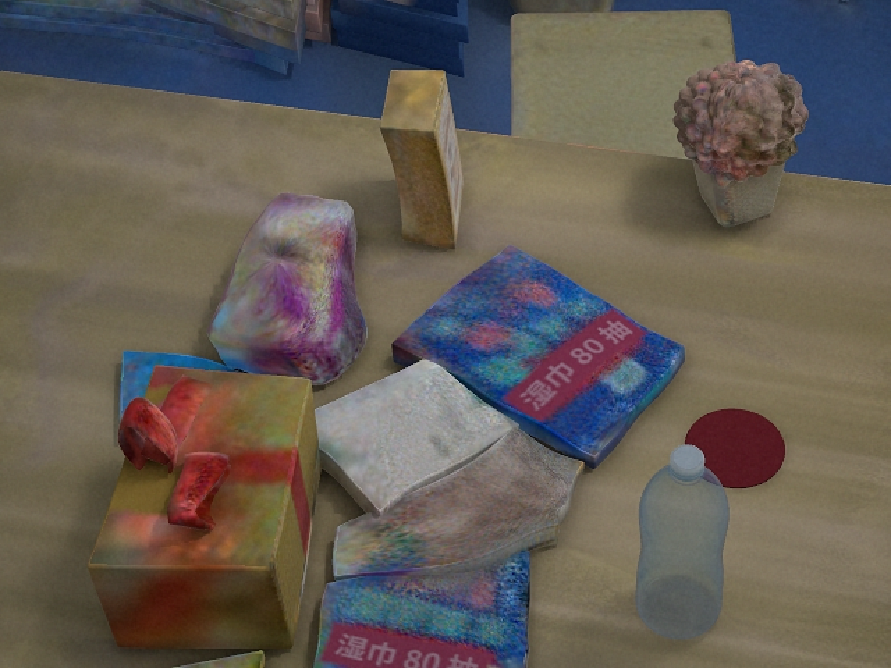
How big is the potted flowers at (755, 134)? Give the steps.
Real span ~ 12.4 cm
Endpoints: (688, 157), (808, 117)
Apparent span = sqrt((808 - 688)**2 + (157 - 117)**2) = 126 px
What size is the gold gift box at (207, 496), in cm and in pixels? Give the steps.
Real span ~ 24.4 cm
Endpoints: (185, 648), (226, 371)
Apparent span = sqrt((226 - 185)**2 + (648 - 371)**2) = 280 px
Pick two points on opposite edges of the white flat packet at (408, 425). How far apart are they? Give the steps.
Real span ~ 15.3 cm
Endpoints: (330, 473), (468, 389)
Apparent span = sqrt((468 - 330)**2 + (473 - 389)**2) = 162 px
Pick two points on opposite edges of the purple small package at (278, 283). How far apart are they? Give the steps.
Real span ~ 12.7 cm
Endpoints: (231, 274), (357, 298)
Apparent span = sqrt((357 - 231)**2 + (298 - 274)**2) = 128 px
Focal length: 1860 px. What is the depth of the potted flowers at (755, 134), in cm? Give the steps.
Depth = focal length * real span / apparent span = 1860 * 12.4 / 126 = 183.0 cm
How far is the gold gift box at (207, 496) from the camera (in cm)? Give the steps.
Depth = focal length * real span / apparent span = 1860 * 24.4 / 280 = 162.1 cm
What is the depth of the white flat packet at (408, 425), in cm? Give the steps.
Depth = focal length * real span / apparent span = 1860 * 15.3 / 162 = 175.7 cm
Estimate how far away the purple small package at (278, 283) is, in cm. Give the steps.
Depth = focal length * real span / apparent span = 1860 * 12.7 / 128 = 184.5 cm
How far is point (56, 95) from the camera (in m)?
2.095
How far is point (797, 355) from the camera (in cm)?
178.2
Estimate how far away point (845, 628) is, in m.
1.582
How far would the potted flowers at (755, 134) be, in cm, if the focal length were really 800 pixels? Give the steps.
Depth = focal length * real span / apparent span = 800 * 12.4 / 126 = 78.7 cm
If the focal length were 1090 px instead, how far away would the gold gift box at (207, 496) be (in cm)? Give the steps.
Depth = focal length * real span / apparent span = 1090 * 24.4 / 280 = 95.0 cm
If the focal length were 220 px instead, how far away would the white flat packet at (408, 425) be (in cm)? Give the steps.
Depth = focal length * real span / apparent span = 220 * 15.3 / 162 = 20.8 cm
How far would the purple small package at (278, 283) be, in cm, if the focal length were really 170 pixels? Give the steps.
Depth = focal length * real span / apparent span = 170 * 12.7 / 128 = 16.9 cm
